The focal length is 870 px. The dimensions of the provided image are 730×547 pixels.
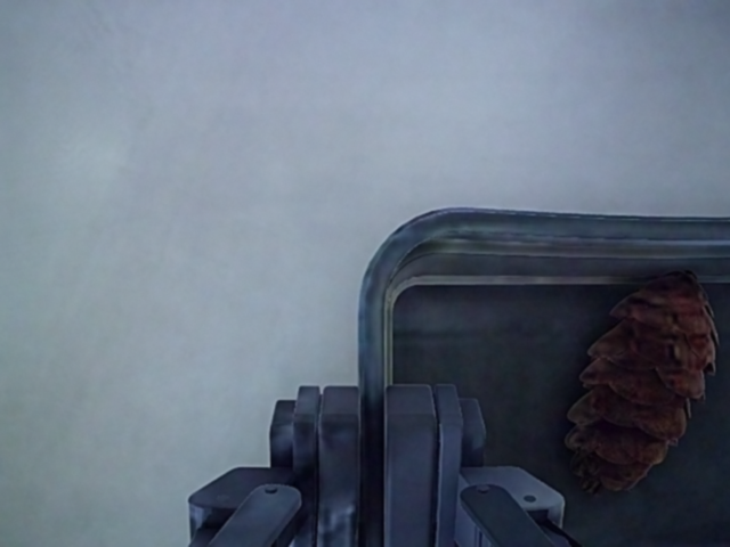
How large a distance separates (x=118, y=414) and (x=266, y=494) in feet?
0.37

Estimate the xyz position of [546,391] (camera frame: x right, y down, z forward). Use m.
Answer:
(0.055, 0.036, 0.262)

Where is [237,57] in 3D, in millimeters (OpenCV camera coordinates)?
(-40, -68, 274)

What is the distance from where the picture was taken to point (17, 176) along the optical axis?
0.26 metres

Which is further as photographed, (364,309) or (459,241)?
(459,241)

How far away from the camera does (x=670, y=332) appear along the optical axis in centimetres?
23.4

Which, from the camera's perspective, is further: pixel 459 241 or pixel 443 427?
pixel 459 241

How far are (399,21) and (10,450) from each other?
181 mm

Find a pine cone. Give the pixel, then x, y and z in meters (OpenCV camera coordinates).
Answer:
(640, 365), at (0.074, 0.025, 0.234)

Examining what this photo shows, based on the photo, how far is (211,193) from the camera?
27.2cm

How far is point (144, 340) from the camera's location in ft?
0.88

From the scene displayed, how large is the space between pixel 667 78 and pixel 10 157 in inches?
8.47

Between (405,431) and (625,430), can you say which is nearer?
(405,431)

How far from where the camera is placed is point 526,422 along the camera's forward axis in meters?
0.26

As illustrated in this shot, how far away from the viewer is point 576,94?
290mm

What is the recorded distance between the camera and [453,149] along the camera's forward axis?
28.4 centimetres

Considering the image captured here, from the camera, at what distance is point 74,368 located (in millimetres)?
264

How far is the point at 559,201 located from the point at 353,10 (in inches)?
3.62
